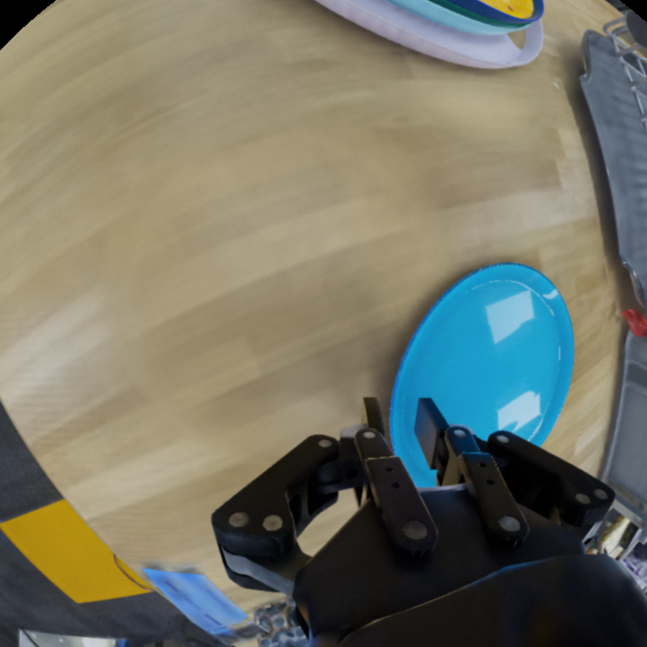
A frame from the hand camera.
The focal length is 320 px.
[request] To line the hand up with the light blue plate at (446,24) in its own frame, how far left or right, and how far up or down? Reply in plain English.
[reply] To center the light blue plate at (446,24) on the tool axis, the gripper moves 0.037 metres right and 0.249 metres up.
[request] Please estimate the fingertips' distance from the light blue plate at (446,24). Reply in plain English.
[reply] The light blue plate at (446,24) is 0.253 metres away.
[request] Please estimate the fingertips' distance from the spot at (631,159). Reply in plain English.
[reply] The spot at (631,159) is 0.341 metres away.
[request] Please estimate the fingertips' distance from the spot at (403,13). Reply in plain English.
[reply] The spot at (403,13) is 0.253 metres away.
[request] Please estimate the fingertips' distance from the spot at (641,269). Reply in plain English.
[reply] The spot at (641,269) is 0.307 metres away.
